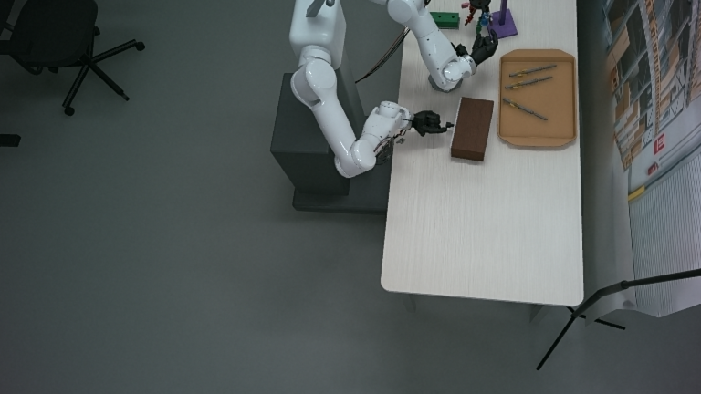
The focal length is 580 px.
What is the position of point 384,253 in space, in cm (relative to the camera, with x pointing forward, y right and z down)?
(215.1, 12.8, 20.9)

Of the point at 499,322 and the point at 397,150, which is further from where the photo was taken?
the point at 499,322

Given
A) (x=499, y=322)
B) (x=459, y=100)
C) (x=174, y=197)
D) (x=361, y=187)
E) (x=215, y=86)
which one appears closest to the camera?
(x=459, y=100)

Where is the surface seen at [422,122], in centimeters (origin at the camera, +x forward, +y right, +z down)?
(214.0, 26.6, -27.6)

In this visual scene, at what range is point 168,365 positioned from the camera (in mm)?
2898

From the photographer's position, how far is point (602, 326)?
2.626 meters

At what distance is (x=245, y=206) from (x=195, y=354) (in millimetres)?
804

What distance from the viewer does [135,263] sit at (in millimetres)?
3131

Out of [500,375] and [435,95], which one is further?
[500,375]

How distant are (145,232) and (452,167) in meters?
1.828

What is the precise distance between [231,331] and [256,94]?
137.2 centimetres

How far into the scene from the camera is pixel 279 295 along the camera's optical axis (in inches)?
115.44

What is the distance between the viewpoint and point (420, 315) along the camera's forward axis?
9.119 feet

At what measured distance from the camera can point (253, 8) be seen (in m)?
3.628

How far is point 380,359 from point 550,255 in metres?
1.058

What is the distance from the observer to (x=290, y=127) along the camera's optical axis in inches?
99.14

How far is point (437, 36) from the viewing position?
200.6 centimetres
